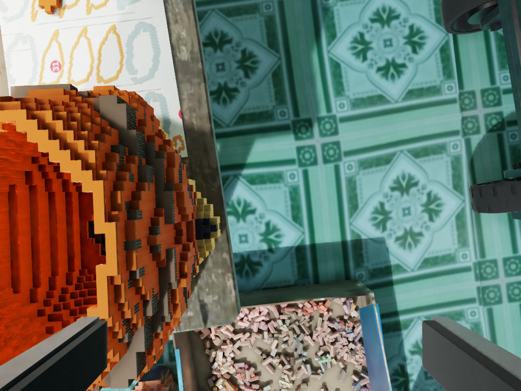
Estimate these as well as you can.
Operator: For the TCP to reach pixel <178, 75>, what translation is needed in the TCP frame? Round it.
Robot: left: 9cm, up: 17cm and forward: 30cm
Operator: Robot, is pixel <9, 250> under 23cm from your finger tips?
Robot: no
Operator: How far do I need to slide sideways to line up with pixel <2, 276>? Round it.
Robot: left: 21cm
Operator: Given the gripper's current pointing direction, how far ahead of the fingertips is pixel <2, 276>? Round it.
Robot: 21cm
